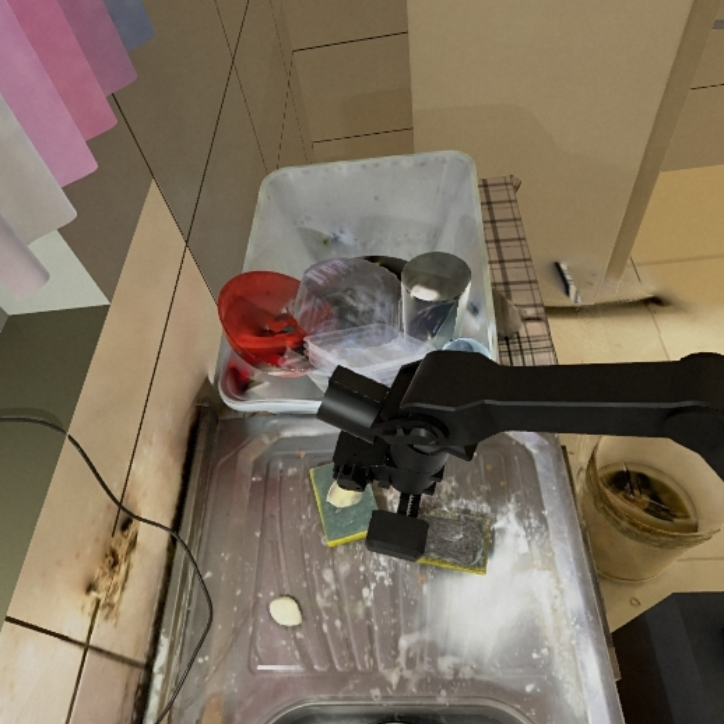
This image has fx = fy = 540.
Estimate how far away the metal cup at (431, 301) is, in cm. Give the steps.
True size ≈ 8.6 cm
Edges: (402, 301), (466, 301)
Size in the image = 466 - 402 = 64 px
Distance from the camera = focal length × true size / size in the image = 540 × 8.6 / 64 = 72.6 cm
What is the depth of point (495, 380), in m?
0.408
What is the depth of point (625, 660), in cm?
77.4
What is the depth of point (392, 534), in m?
0.555
